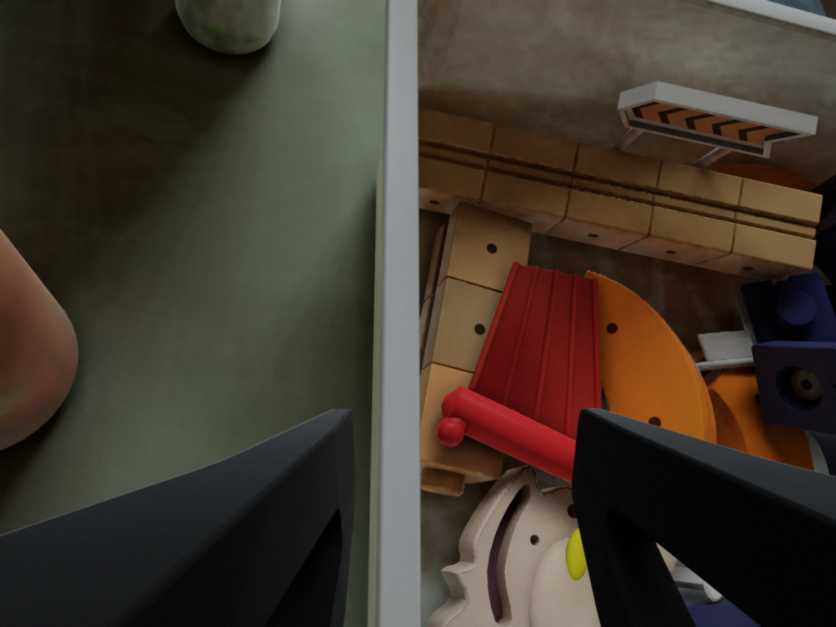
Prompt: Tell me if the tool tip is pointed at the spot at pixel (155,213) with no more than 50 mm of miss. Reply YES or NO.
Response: NO

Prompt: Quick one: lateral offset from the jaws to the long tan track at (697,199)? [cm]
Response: right: 11.0 cm

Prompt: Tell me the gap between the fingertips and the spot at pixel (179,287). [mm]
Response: ~185 mm

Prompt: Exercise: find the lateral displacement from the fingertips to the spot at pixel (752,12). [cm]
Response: right: 11.9 cm

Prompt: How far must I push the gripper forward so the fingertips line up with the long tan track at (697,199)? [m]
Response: ~0.177 m

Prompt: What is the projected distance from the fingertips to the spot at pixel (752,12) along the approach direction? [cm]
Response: ~17.5 cm

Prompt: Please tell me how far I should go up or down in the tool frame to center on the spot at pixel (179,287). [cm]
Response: down: 2.4 cm

